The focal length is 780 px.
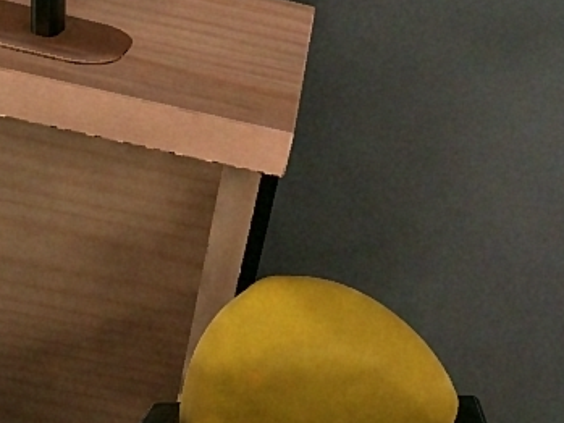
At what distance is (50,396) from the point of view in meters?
0.404

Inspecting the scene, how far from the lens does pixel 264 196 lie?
0.301m

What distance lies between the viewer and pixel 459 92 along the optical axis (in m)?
0.371

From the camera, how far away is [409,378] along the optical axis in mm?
130

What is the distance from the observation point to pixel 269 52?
0.277 meters

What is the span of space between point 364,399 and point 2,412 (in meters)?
0.327

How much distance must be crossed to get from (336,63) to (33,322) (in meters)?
0.188

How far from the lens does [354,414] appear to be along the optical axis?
131 mm

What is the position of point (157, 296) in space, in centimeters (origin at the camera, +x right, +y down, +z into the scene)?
(-5.7, 3.9, 37.1)

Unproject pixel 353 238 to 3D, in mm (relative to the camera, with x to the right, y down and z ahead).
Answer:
(39, 14, 418)

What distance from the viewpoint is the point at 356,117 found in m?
0.382

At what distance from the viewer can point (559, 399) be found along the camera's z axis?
0.463 m

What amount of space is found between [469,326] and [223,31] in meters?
0.241
